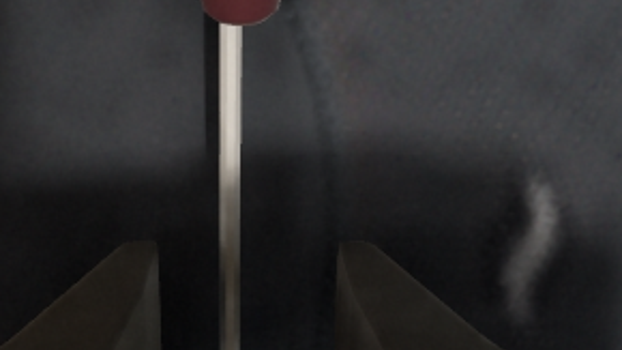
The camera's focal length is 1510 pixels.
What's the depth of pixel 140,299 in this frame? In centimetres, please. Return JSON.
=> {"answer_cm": 10.9}
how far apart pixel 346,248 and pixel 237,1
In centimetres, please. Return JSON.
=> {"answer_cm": 2.3}
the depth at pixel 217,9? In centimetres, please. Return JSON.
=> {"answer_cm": 11.7}
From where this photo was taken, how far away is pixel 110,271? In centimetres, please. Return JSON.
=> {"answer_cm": 11.6}
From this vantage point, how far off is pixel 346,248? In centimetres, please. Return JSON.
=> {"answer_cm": 12.5}
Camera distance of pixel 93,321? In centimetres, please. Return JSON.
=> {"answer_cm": 10.1}
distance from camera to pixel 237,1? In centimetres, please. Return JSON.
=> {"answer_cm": 11.6}
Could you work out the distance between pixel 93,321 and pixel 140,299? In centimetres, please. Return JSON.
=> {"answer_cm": 0.8}
